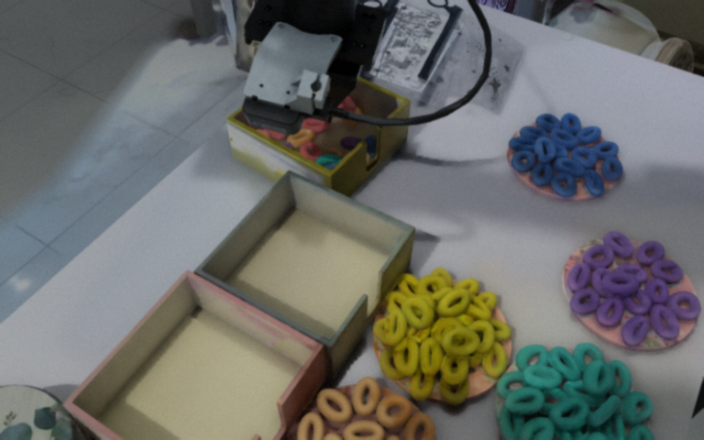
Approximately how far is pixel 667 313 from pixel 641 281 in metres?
0.031

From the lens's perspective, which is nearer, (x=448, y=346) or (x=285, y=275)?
(x=448, y=346)

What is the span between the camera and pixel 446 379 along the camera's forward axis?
417 mm

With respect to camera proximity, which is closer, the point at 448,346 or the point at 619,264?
the point at 448,346

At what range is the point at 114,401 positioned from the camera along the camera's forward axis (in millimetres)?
417

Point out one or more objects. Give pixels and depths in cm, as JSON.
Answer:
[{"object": "purple hair tie", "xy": [595, 304], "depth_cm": 46.2}, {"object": "tan hair tie", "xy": [403, 419], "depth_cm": 40.7}, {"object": "grey box", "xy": [326, 279], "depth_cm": 48.1}, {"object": "pinkish round disc", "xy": [527, 180], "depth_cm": 55.3}]

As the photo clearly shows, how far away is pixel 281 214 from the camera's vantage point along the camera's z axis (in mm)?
517

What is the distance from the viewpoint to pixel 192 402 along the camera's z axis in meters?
0.417

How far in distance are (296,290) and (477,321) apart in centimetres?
13.6

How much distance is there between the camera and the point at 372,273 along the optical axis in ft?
1.588

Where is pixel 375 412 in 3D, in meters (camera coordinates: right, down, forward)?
(0.016, 0.129, 0.417)

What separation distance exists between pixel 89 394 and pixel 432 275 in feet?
0.813

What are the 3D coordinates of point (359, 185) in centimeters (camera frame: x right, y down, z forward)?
(0.7, -3.1, 55.3)

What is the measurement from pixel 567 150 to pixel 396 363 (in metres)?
0.280

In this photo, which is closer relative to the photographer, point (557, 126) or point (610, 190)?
point (610, 190)

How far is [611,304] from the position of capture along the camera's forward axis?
1.521 feet

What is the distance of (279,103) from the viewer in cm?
43.9

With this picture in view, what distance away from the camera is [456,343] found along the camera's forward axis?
43.5 cm
